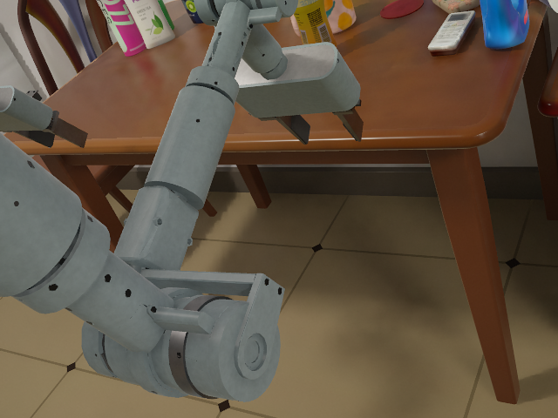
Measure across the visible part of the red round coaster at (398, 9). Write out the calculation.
Actual span ≈ 9.0 cm
Opposite edges: (380, 13), (423, 2)
Span in the image = √((423 − 380)² + (13 − 2)²) = 44 px
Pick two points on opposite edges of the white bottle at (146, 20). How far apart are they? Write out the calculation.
Actual span ≈ 7.3 cm
Opposite edges: (137, 25), (162, 13)
Span in the image = √((162 − 137)² + (25 − 13)²) = 28 px
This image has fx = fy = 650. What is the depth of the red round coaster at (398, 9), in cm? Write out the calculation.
Depth = focal length × actual span / span in the image = 650 × 9.0 / 44 = 133.0 cm
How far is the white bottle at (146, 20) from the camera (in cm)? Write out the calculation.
Depth = focal length × actual span / span in the image = 650 × 7.3 / 28 = 169.5 cm
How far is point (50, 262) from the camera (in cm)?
35.5
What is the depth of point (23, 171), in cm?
34.4
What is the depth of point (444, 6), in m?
1.265
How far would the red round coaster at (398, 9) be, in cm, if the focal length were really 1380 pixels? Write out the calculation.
Depth = focal length × actual span / span in the image = 1380 × 9.0 / 44 = 282.3 cm
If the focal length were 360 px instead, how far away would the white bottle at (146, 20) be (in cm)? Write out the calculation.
Depth = focal length × actual span / span in the image = 360 × 7.3 / 28 = 93.9 cm
